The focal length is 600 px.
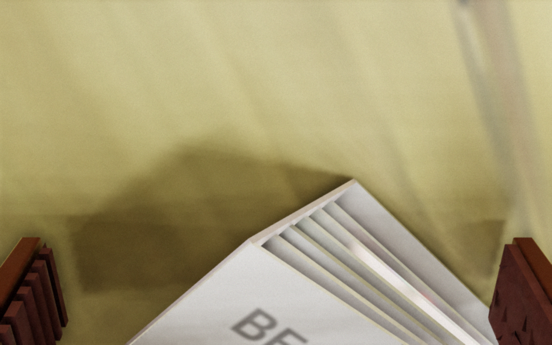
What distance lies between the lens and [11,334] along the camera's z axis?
0.104 metres

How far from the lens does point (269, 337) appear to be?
98mm

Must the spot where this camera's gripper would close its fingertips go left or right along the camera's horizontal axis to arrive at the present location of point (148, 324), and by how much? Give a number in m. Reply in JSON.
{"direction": "left", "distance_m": 0.020}

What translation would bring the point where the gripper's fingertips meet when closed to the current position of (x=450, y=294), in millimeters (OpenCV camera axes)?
(41, 5, 12)

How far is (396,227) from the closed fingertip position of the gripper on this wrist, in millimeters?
29

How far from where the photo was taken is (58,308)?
0.128 m

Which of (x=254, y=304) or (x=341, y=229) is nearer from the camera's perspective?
(x=254, y=304)

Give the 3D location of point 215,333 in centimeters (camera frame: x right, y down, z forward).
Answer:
(-1.0, 2.6, 9.6)

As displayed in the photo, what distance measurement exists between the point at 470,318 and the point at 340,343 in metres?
0.058

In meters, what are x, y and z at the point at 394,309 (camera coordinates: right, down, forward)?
(0.023, 0.027, 0.116)

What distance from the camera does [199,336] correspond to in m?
0.096

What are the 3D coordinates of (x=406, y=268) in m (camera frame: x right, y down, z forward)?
(0.029, 0.021, 0.130)

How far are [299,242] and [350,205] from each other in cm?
2.6

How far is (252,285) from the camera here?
0.298 ft

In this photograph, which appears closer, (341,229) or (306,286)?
(306,286)

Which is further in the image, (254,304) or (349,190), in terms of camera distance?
(349,190)

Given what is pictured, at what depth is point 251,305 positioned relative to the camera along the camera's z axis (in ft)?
0.306

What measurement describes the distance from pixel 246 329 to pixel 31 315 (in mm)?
45

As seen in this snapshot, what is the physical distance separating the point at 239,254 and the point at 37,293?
0.051 m

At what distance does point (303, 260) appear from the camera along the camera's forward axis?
0.101 metres

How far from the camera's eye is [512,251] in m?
0.121

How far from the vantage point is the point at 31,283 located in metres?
0.114

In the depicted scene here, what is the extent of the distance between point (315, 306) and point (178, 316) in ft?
0.071
